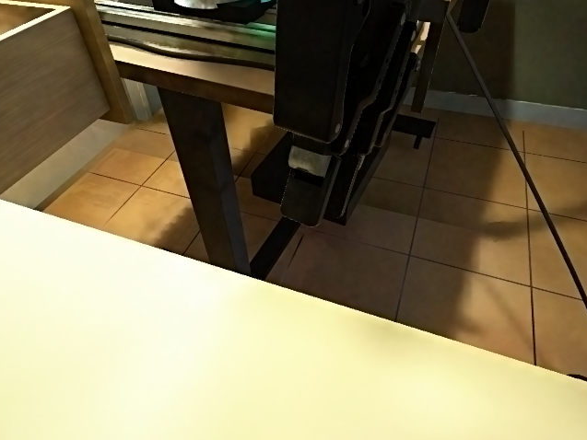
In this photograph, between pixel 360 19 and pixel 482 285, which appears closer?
pixel 360 19

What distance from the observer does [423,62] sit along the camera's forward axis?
1.947ft

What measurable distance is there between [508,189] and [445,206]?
272mm

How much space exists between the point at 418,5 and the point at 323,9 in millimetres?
99

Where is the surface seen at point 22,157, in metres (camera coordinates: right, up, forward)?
(-0.354, 0.081, 0.485)

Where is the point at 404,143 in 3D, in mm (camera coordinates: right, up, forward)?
(484, 340, 1739)

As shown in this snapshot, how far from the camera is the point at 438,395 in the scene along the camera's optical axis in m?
0.088

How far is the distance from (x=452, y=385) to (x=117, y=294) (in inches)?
3.49

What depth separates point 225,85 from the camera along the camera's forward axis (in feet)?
1.703

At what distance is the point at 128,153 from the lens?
1721 mm

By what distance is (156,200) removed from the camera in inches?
59.05

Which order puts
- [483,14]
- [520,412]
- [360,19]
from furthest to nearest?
1. [483,14]
2. [360,19]
3. [520,412]

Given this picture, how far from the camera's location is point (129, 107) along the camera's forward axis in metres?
0.615

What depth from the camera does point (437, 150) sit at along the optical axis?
1.697m

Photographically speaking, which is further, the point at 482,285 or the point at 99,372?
the point at 482,285

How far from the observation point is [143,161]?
1.676 meters

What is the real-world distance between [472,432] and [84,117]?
62.8 centimetres

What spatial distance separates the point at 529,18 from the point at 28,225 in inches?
76.35

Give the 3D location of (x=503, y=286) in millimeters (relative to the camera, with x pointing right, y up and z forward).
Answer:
(635, -203, 1212)

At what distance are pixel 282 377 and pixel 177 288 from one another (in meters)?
0.039

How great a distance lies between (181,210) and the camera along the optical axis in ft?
4.785

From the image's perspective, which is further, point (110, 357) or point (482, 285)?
point (482, 285)

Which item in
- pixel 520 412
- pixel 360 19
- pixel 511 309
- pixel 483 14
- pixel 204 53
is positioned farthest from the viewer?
pixel 511 309
